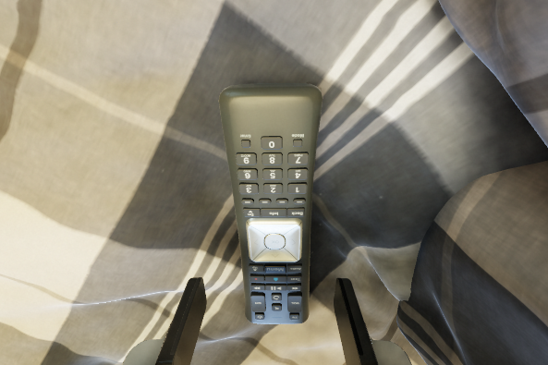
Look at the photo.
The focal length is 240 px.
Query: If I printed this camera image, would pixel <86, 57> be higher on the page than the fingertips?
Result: yes
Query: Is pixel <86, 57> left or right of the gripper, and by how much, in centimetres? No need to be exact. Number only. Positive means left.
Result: +9
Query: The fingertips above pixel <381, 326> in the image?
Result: yes
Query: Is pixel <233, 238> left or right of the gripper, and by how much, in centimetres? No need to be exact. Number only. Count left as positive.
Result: +3
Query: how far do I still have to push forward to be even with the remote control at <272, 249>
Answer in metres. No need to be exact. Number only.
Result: 0.03
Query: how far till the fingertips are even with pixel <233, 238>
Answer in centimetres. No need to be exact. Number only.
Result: 5
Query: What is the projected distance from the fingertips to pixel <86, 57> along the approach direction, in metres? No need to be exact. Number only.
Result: 0.03
